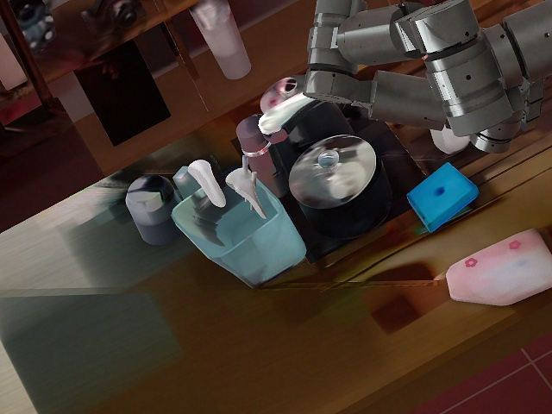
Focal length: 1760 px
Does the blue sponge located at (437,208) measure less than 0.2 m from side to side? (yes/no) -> Yes
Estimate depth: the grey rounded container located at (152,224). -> 3.01 m
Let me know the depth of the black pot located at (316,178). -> 2.94 m
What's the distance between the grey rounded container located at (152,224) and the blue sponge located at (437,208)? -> 0.50 m
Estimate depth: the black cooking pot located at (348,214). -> 2.91 m
